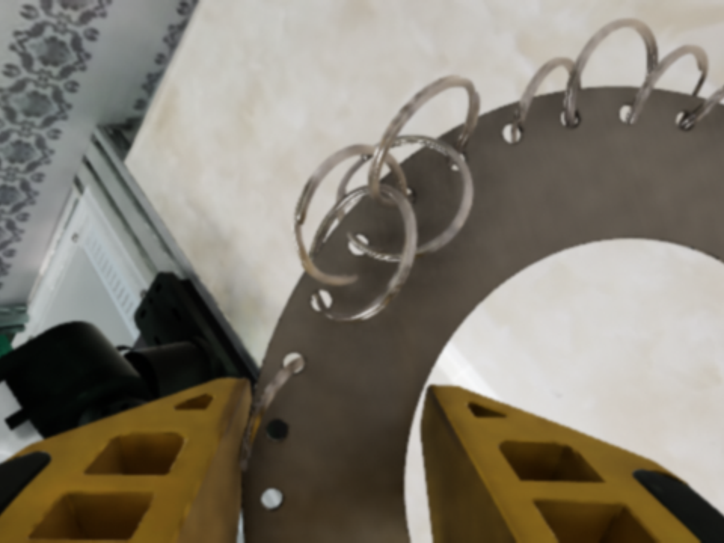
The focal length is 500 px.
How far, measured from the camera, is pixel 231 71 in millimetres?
427

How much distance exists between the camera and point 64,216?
60.2 centimetres

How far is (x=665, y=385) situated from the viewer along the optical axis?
0.266 metres

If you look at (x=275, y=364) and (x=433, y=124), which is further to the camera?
(x=433, y=124)

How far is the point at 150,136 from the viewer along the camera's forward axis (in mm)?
495

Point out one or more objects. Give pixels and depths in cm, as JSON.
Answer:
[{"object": "grey ring", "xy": [323, 442], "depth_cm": 8.3}]

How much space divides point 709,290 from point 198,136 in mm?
399

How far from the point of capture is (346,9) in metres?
0.361

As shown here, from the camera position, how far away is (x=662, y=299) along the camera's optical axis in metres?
0.265

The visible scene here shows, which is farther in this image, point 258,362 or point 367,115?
point 258,362

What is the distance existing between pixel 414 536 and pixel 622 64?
0.315 m

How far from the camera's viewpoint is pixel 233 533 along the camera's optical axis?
3.17 inches

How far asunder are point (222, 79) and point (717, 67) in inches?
13.82

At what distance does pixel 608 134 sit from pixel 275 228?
1.096 feet

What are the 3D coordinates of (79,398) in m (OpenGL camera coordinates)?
(-0.174, -0.079, -0.298)

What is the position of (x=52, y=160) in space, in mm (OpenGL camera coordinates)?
(-350, 125, -543)

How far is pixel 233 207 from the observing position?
43.3 cm

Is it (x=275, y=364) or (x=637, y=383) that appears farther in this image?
(x=637, y=383)
